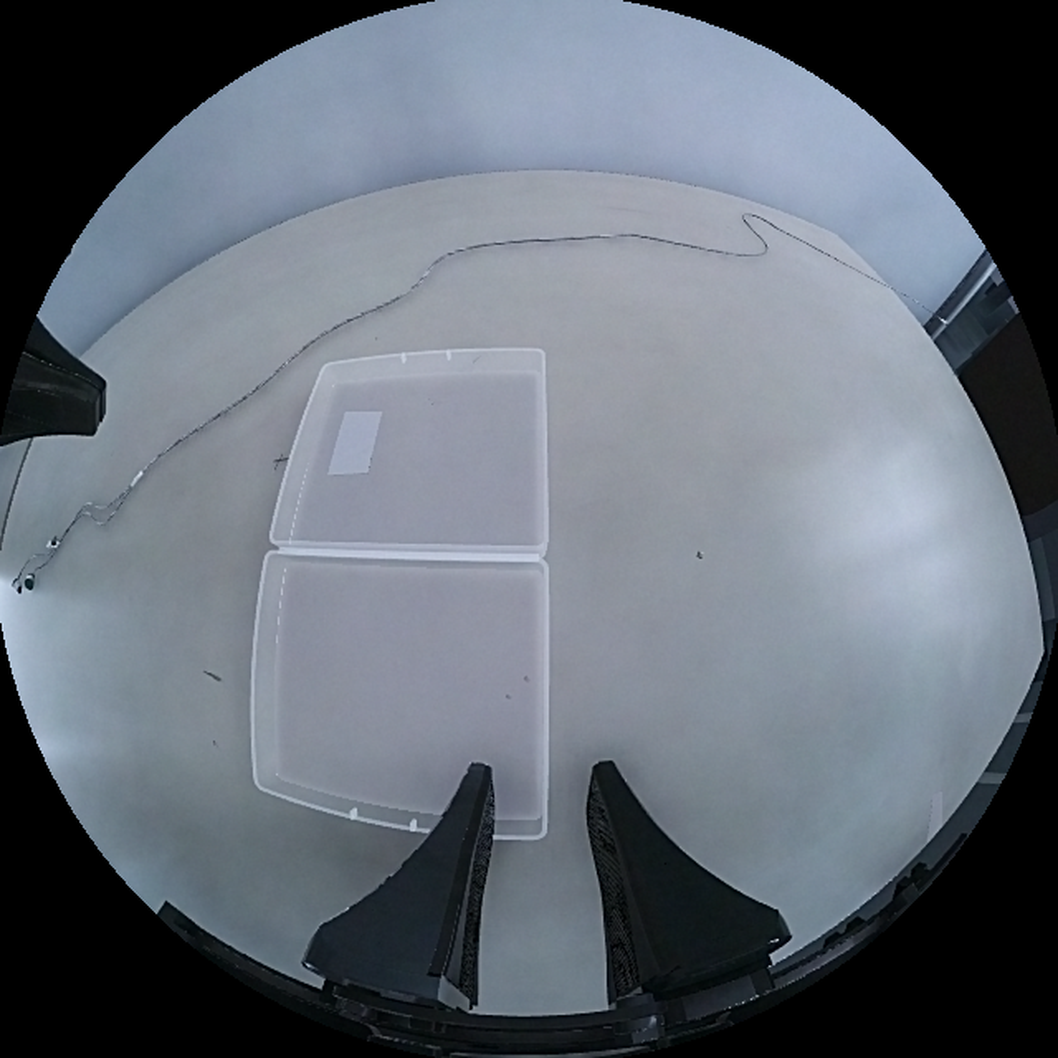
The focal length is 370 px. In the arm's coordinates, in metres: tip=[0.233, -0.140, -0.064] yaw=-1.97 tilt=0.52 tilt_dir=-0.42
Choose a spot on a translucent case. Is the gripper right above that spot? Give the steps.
Translucent case: at (352, 706)
Where the gripper would land: (538, 773)
Error right in the picture ≈ -0.067 m
Error up in the picture ≈ 0.020 m
Picture right, in the arm's axes = (cos(yaw), sin(yaw)) = (cos(-1.97), sin(-1.97)) = (-0.389, -0.921)
Picture up, in the arm's axes = (-sin(yaw), cos(yaw)) = (0.921, -0.389)
Move = error right * picture right + error up * picture up = -0.067 * (-0.389, -0.921) + 0.020 * (0.921, -0.389) = (0.044, 0.054) m
Target = tip + move = (0.233, -0.140) + (0.044, 0.054) = (0.277, -0.086) m
Length of the move = sqrt(0.044^2 + 0.054^2) = 0.070 m
Lined up (within 0.02 m)? 0.070 >= 0.02, so no
